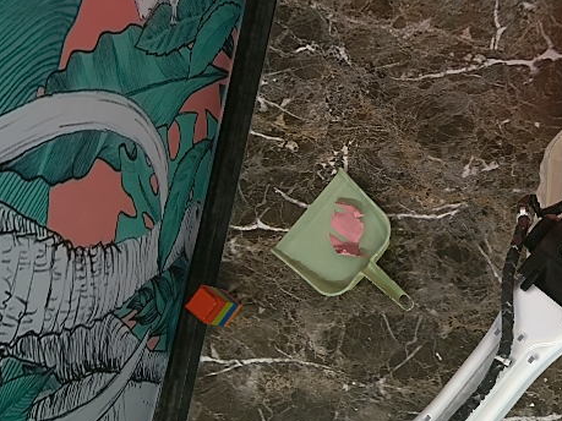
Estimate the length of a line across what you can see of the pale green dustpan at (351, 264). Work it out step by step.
Real size ≈ 11.1 cm
Edge pixels: (326, 295), (389, 222)
Size in pixels = √((389 − 326)² + (295 − 222)²) = 96 px
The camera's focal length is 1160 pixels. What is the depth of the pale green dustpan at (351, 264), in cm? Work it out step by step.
Depth = focal length × real size / size in pixels = 1160 × 11.1 / 96 = 134.1 cm
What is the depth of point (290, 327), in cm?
136.0
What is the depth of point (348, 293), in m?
1.35
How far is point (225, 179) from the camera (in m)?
1.47
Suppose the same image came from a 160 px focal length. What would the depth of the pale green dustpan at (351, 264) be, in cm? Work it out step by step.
Depth = focal length × real size / size in pixels = 160 × 11.1 / 96 = 18.5 cm
